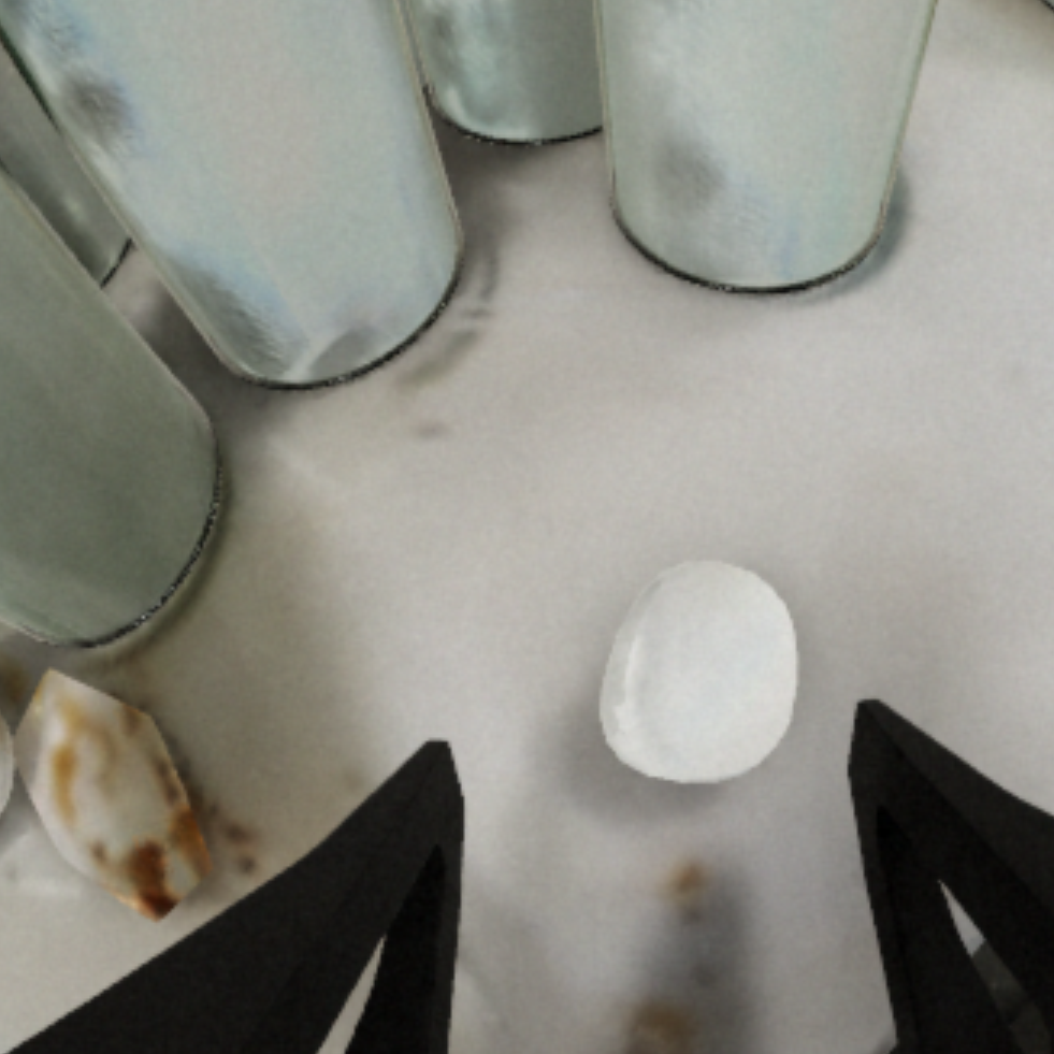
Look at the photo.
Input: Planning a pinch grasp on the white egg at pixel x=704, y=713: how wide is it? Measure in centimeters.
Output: 3.0
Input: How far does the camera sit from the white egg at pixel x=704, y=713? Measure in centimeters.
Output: 12.3
